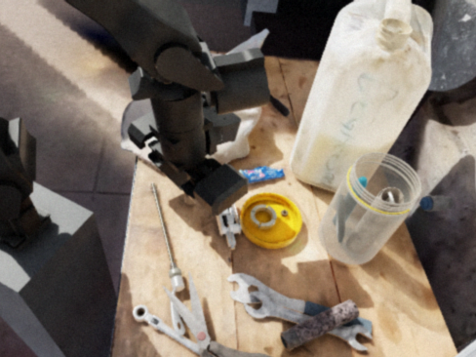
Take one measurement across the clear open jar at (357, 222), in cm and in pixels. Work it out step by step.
Actual size ≈ 16.1 cm
Edges: (334, 258), (400, 159)
Size in the image = √((400 − 334)² + (258 − 159)²) = 119 px
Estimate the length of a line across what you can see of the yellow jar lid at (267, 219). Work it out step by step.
Actual size ≈ 9.1 cm
Edges: (242, 206), (297, 234)
Size in the image = √((297 − 242)² + (234 − 206)²) = 62 px
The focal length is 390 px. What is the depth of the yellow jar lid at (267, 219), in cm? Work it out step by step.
Distance from the camera = focal length × actual size ÷ size in the image = 390 × 9.1 ÷ 62 = 57.2 cm
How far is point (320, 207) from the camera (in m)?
0.614
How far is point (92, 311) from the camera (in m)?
0.702
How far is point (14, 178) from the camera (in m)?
0.412
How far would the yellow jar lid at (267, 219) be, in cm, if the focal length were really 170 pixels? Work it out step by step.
Distance from the camera = focal length × actual size ÷ size in the image = 170 × 9.1 ÷ 62 = 25.0 cm
